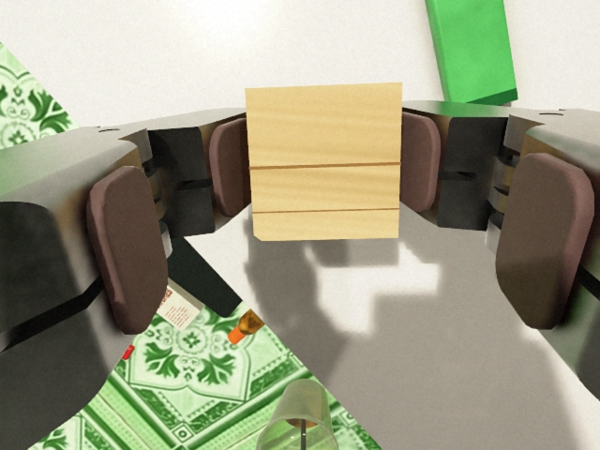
which one closer to camera, the spot at pixel (237, 146) or the spot at pixel (447, 22)?
The spot at pixel (237, 146).
Camera-to-pale rectangular wood block @ (295, 179) range?
11 centimetres.
does the spot at pixel (540, 215) sit further than 10 centimetres away from the lens
Return a boolean.
False
Hey, which is nearer the camera, the spot at pixel (464, 30) or the spot at pixel (179, 310)?
The spot at pixel (464, 30).
what depth is the spot at pixel (343, 155) at
11 centimetres.
